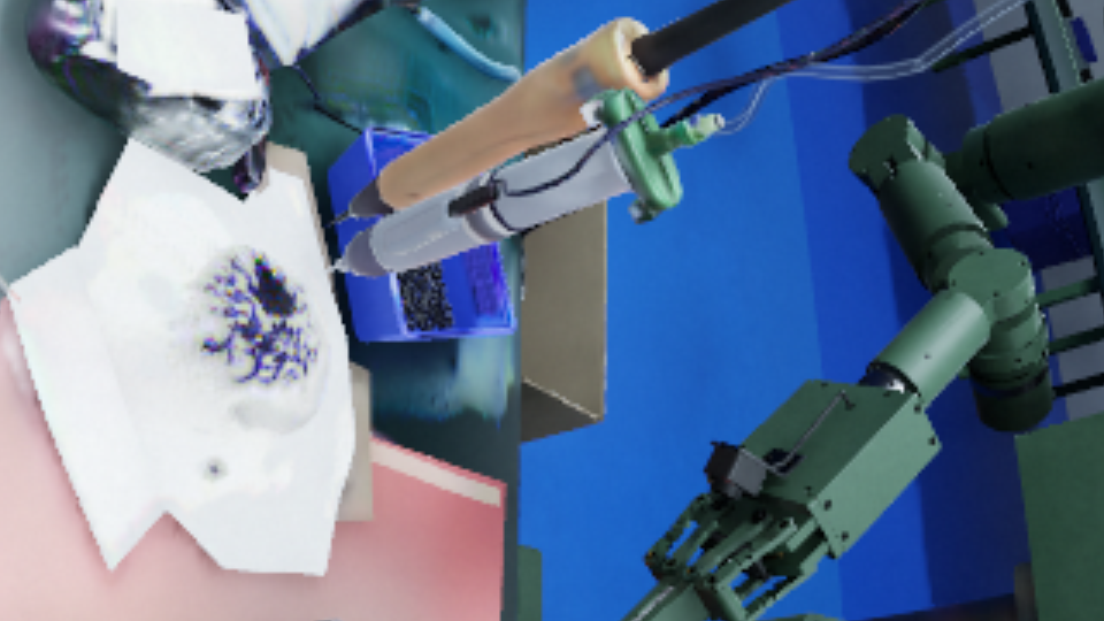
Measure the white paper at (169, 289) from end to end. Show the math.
Actual span ≈ 20.7 cm
Opposite edges: (127, 139), (247, 568)
Apparent span = √((247 − 127)² + (568 − 139)²) = 445 px
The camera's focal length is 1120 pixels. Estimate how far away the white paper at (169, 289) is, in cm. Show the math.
Distance = focal length × actual span ÷ apparent span = 1120 × 20.7 ÷ 445 = 52.1 cm
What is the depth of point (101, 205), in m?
0.484
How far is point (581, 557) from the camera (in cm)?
191.5
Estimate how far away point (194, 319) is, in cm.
48.4
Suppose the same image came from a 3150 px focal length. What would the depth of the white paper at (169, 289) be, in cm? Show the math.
Distance = focal length × actual span ÷ apparent span = 3150 × 20.7 ÷ 445 = 146.5 cm
